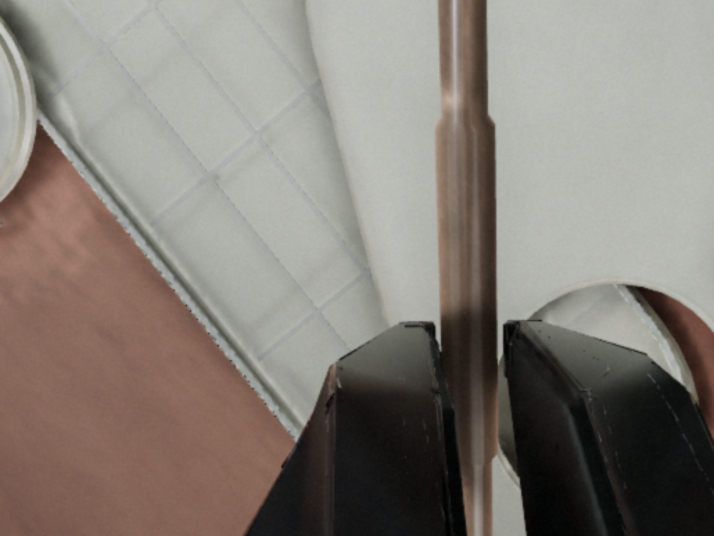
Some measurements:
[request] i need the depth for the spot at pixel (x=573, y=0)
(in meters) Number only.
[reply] 0.154
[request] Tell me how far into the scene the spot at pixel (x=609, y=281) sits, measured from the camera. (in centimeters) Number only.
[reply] 15.6
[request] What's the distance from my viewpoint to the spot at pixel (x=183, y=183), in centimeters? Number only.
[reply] 17.0
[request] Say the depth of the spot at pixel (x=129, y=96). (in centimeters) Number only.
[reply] 17.1
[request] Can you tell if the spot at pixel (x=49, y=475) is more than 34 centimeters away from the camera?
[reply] nope
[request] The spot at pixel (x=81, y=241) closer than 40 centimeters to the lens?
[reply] yep
